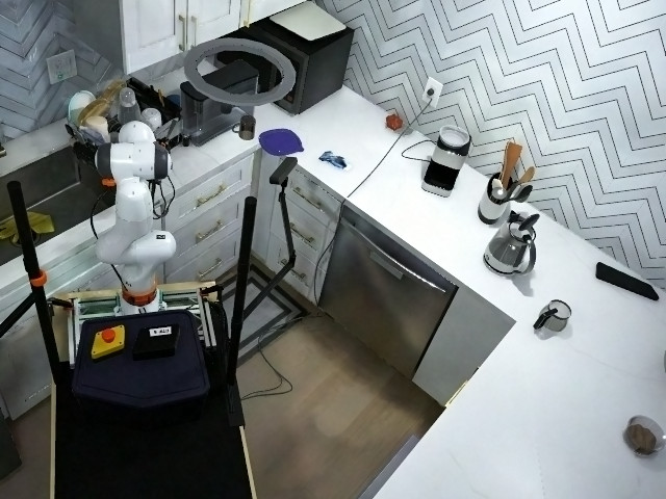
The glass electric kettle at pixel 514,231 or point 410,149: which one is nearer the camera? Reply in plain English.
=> Between the glass electric kettle at pixel 514,231 and point 410,149, the one closer to the camera is the glass electric kettle at pixel 514,231.
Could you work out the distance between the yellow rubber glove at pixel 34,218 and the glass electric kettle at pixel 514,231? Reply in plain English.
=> The distance of the yellow rubber glove at pixel 34,218 from the glass electric kettle at pixel 514,231 is about 6.5 ft.
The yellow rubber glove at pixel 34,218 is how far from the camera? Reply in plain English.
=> Measured from the camera, the yellow rubber glove at pixel 34,218 is 9.0 ft away.
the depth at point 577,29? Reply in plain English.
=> Looking through the camera, point 577,29 is about 8.1 ft away.
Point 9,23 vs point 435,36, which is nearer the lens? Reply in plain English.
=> Of point 435,36 and point 9,23, the one nearer the lens is point 9,23.
